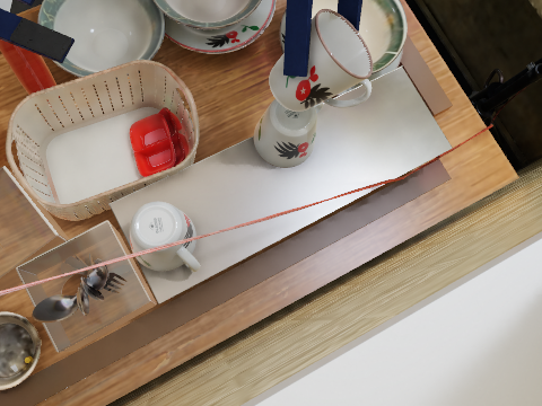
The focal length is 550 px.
1. Give me the depth of the red sauce dish near column 143, row 143. Measure in centimetres. Just the number.
81.4
2. Give me the depth of the clear container near column 6, row 201. Measure in centimetres. Just the number.
69.5
3. Give me the depth of the spot at column 105, row 104. Measure in centimetres. Just the number.
78.8
